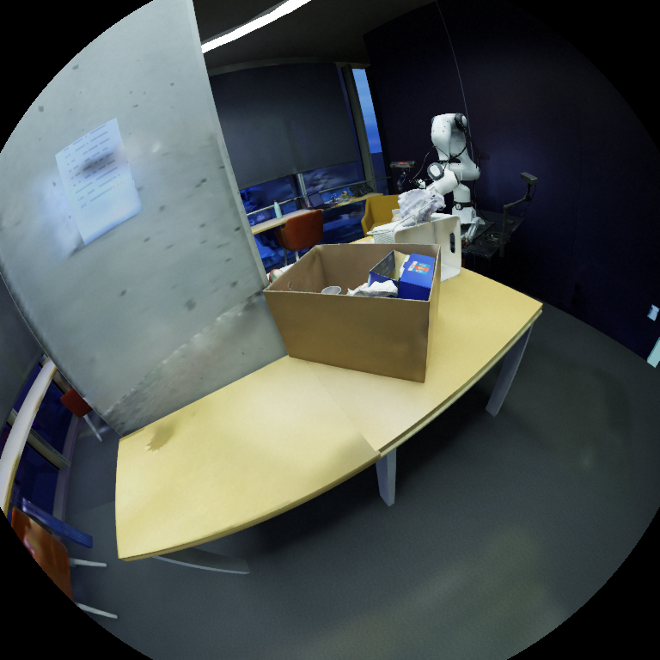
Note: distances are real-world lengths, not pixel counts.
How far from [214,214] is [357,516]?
1.33 metres

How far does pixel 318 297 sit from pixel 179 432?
620 mm

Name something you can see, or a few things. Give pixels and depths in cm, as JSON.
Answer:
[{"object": "brown cardboard box", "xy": [308, 315], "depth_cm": 70.7}]

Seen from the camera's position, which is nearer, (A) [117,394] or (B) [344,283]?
(A) [117,394]

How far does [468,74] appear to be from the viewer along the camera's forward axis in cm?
121.9

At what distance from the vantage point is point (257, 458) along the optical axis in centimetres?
59.2

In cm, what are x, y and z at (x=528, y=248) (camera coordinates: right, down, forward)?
(182.4, -74.8, 180.3)

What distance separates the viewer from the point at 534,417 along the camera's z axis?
1.12m

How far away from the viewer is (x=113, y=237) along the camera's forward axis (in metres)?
0.46

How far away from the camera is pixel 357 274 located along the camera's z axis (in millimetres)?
970

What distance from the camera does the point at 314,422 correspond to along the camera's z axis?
2.152ft

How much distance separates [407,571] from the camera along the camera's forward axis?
2.390 ft

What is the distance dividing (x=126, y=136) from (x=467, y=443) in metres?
1.82

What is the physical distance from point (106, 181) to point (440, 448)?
66.84 inches

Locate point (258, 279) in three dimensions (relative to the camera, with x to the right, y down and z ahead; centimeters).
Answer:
(-21.1, -14.8, 72.9)

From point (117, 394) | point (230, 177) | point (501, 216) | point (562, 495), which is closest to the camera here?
point (230, 177)

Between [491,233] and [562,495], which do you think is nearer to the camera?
[562,495]

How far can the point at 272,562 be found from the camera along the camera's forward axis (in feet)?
2.79
